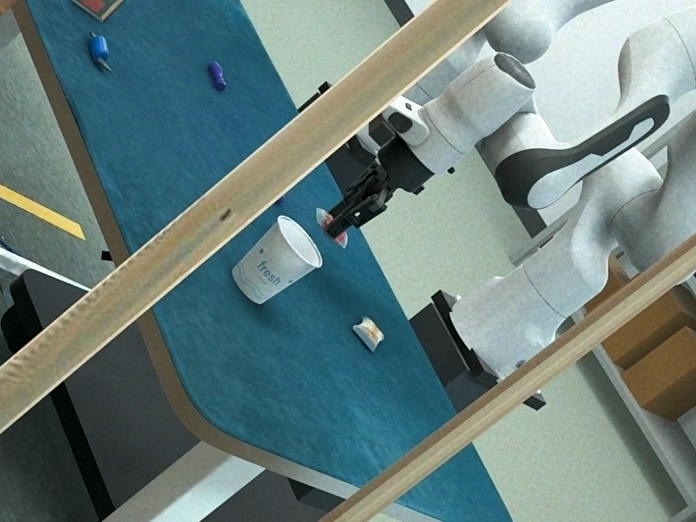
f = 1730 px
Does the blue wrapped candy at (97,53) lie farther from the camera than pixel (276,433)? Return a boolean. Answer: true
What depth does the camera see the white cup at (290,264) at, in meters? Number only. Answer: 2.1
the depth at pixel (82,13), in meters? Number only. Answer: 2.4
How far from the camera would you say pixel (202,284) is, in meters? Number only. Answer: 2.1
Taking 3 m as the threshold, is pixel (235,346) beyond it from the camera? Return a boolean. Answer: false
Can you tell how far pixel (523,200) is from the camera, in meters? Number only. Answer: 2.3
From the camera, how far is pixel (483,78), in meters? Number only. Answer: 2.3
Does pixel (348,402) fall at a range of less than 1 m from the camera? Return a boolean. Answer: false
